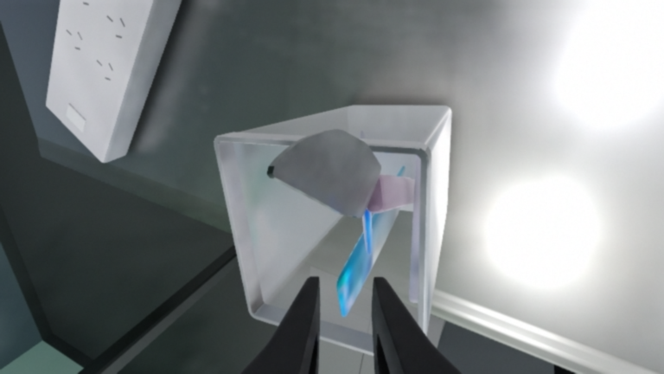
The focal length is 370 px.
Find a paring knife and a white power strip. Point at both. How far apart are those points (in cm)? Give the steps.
Paring knife: at (340, 177), depth ≈ 9.3 cm
White power strip: at (128, 51), depth ≈ 26.9 cm
Offset across the image ≈ 17.7 cm
Depth offset = 26.9 − 9.3 = 17.6 cm
Distance = √(offset across the image² + depth offset²) = √(17.7² + 17.6²) = 25.0 cm
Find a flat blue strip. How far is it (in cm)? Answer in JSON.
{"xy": [367, 234], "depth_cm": 13.9}
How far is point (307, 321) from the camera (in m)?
0.081
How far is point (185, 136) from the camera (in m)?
0.323
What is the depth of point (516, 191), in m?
0.220
